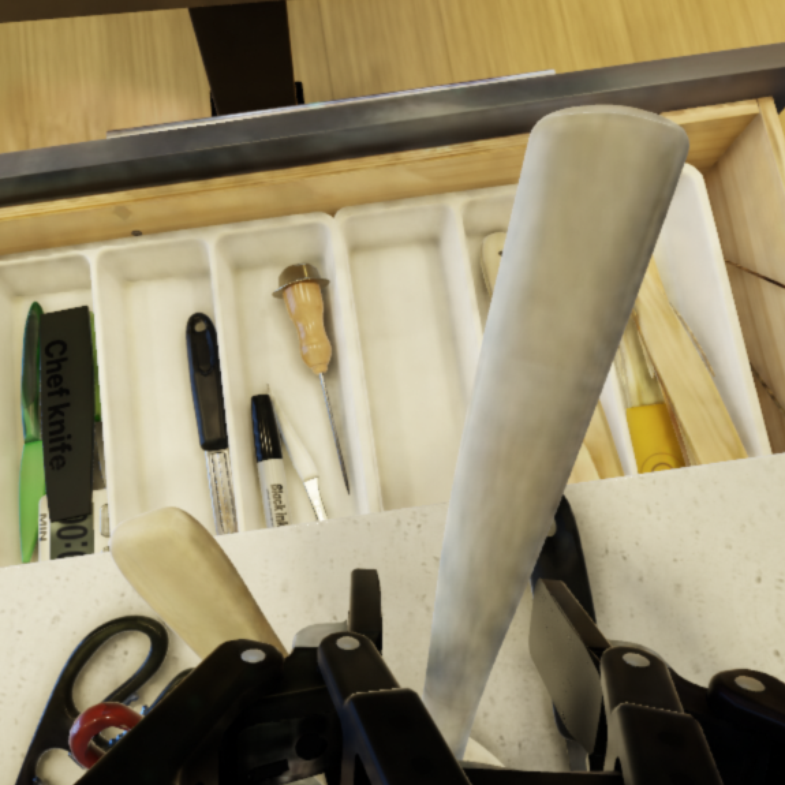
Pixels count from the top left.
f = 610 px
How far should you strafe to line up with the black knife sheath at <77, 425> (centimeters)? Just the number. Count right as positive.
-24
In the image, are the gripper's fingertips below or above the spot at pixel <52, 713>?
above
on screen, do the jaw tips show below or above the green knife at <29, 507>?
below
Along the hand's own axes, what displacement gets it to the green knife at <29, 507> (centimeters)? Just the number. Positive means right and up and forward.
-28, -6, 29
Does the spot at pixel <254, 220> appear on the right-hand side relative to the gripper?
no
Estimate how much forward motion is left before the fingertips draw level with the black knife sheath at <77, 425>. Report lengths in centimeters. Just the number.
31
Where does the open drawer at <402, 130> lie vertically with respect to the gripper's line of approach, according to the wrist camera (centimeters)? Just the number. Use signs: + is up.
21
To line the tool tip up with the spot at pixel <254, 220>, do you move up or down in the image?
up
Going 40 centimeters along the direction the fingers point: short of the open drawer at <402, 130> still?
no
